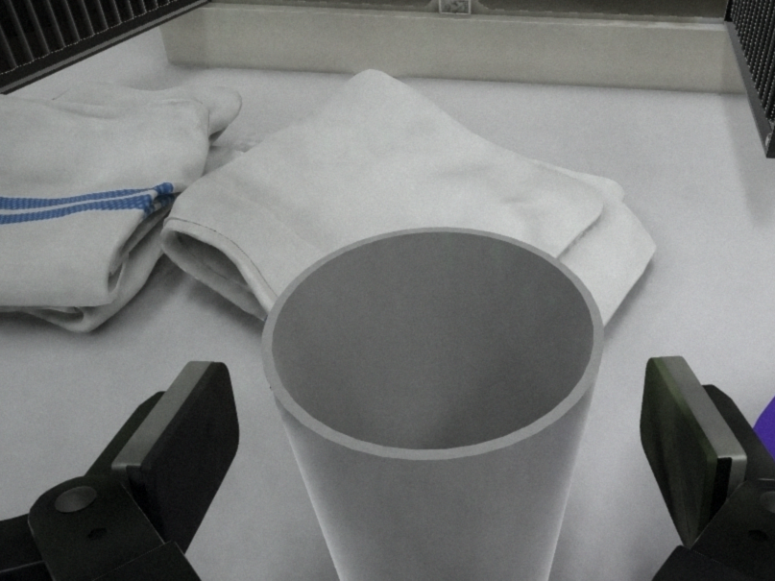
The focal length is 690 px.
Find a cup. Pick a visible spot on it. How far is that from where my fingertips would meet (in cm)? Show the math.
Where the fingertips would meet: pixel (442, 359), depth ≈ 15.6 cm
Cup: pixel (472, 393), depth ≈ 18.7 cm
Ahead = object depth - fingertip depth = 18.7 - 15.6 = 3.1 cm
Right of the fingertips ≈ 0.7 cm
Down from the fingertips ≈ 1.3 cm
Straight-line distance = √(ahead² + right² + down²) = √(3.1² + 0.7² + 1.3²) = 3.4 cm
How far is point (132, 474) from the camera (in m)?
0.11
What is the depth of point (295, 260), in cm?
27.6
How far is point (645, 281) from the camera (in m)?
0.33
